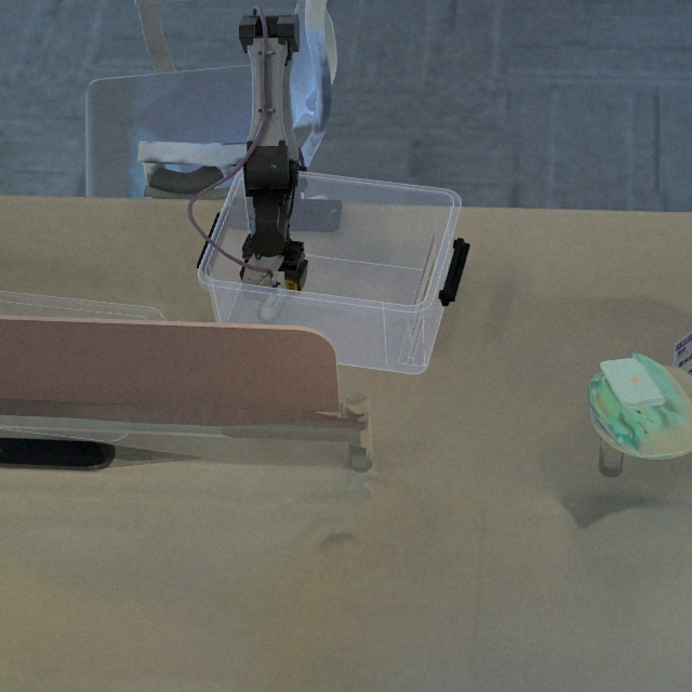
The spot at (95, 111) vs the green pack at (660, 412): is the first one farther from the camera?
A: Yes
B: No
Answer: A
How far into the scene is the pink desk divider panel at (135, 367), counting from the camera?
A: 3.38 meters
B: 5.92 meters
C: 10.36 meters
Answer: A
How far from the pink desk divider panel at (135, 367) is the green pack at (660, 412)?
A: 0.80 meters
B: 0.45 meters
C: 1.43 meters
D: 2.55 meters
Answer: A
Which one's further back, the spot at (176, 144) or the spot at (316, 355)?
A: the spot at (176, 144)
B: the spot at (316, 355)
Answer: A
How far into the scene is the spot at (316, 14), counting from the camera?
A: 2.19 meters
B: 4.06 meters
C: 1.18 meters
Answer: B
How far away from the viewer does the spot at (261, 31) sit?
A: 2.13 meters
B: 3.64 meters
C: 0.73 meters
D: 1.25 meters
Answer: B
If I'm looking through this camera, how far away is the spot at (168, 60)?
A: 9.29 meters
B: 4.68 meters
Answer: B
